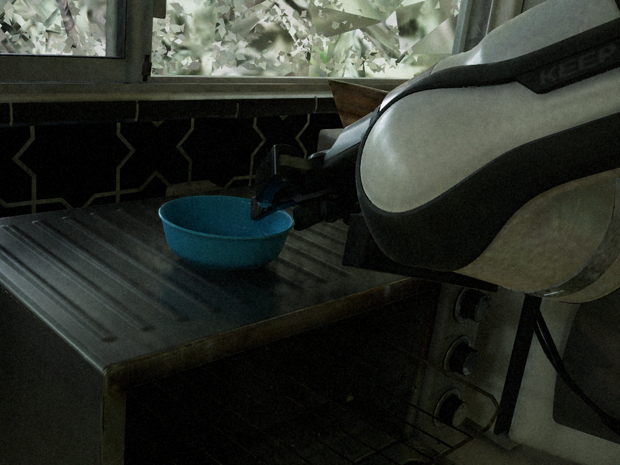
The point at (330, 82) is how far from the camera (cm)? 98 centimetres
Give the range difference of the point at (158, 161) relative to the point at (168, 310). Use cm. 41 centimetres
Is the blue bowl @ (217, 243) nearer the camera than the point at (548, 424) is? Yes
Estimate how far from the lens the point at (49, 330) is. Use cm. 47 centimetres
